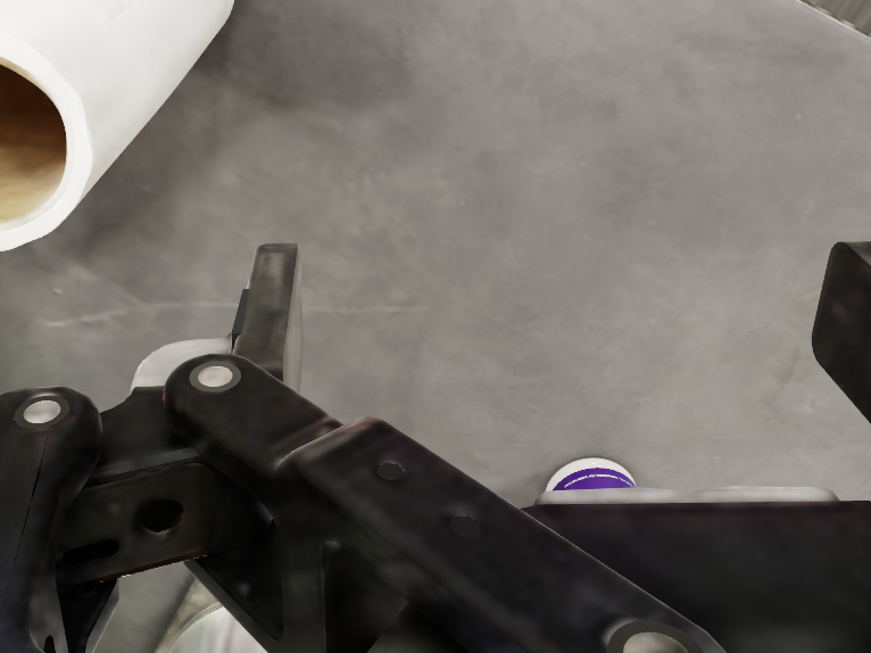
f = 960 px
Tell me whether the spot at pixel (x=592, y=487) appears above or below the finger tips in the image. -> below
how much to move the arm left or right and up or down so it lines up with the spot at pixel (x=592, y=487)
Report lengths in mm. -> right by 83 mm, down by 233 mm
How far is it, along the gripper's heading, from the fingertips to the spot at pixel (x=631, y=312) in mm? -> 245 mm
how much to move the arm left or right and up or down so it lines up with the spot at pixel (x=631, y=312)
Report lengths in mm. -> right by 99 mm, down by 151 mm
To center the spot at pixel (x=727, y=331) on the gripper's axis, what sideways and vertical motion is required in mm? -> right by 146 mm, down by 161 mm
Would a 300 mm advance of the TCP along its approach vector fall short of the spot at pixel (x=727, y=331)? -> no
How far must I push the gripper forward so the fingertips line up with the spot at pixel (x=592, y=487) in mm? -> 219 mm
